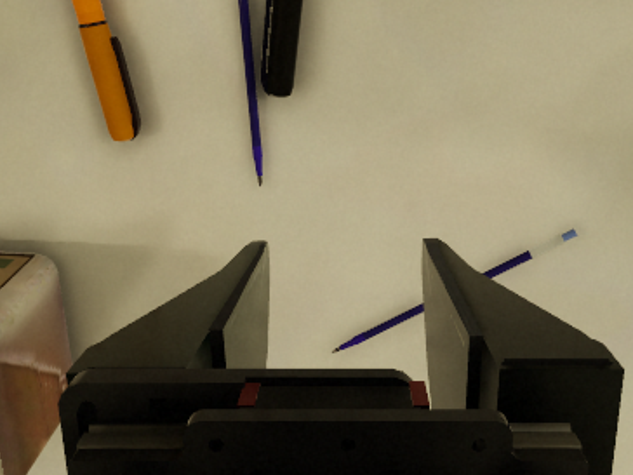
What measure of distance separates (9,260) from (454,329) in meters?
0.248

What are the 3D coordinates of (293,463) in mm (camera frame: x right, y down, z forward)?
(-3, 35, 102)

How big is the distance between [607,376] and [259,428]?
6.1cm

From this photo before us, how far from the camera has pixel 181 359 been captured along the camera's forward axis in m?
0.122

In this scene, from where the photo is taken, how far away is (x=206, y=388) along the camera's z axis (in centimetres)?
11.2

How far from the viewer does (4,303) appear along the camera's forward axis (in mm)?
289

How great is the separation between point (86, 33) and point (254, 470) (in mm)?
219

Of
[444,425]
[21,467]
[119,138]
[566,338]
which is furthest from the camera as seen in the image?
[21,467]

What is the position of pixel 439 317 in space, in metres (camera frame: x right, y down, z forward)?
(0.030, 0.020, 0.162)

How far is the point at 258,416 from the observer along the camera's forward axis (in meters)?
0.101

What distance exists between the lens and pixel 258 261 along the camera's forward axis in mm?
172

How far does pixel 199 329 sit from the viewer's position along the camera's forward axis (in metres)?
0.134

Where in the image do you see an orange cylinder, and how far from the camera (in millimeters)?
(115, 66), 277 millimeters

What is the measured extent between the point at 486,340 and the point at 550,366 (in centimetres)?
1.4

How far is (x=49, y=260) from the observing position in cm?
32.7

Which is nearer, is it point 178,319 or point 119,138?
point 178,319

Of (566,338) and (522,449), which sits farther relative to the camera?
(566,338)

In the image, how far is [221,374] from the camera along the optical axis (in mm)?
114
